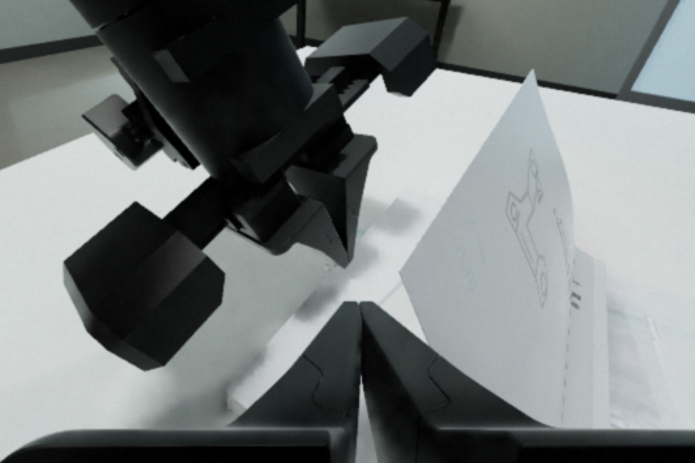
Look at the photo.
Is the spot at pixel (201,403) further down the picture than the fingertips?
yes
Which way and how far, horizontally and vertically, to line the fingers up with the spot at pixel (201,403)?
left: 0.068 meters; down: 0.076 meters
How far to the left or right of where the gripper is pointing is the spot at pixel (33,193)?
left: 0.248 meters
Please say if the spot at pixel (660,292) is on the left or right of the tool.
right
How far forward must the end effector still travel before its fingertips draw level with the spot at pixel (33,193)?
0.193 meters
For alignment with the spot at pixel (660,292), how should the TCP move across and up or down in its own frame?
right: 0.224 meters; down: 0.065 meters
